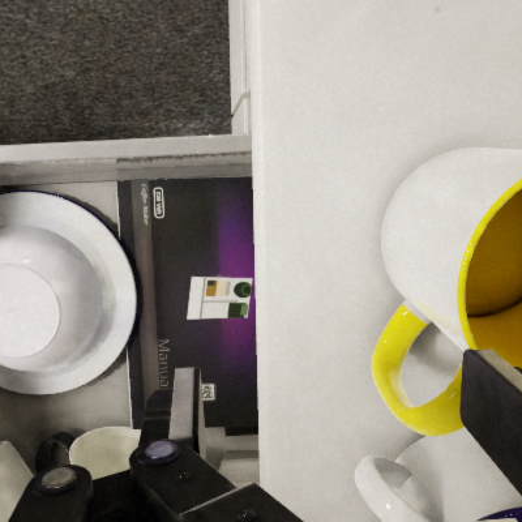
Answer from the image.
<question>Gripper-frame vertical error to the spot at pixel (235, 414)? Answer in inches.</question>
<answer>down 6.9 in</answer>
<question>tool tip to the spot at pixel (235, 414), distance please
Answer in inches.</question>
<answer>13.7 in</answer>
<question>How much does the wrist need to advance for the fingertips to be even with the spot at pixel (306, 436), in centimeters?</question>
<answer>11.3 cm</answer>
